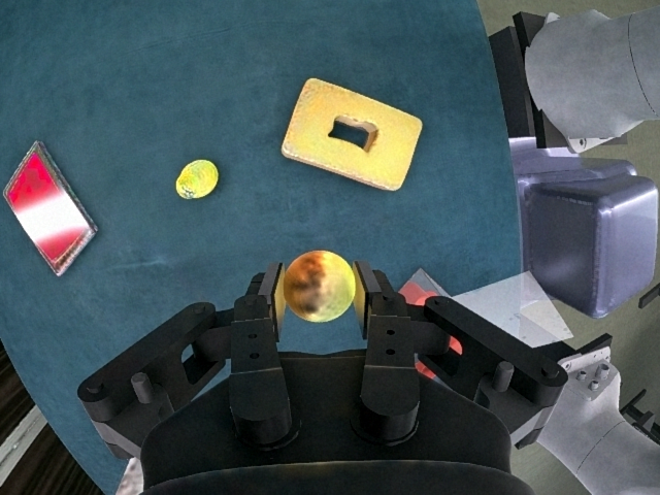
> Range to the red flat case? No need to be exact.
26 cm.
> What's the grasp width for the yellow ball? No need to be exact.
3 cm.
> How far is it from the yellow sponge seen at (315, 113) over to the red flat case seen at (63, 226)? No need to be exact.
27 cm.
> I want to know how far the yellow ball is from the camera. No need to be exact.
14 cm.
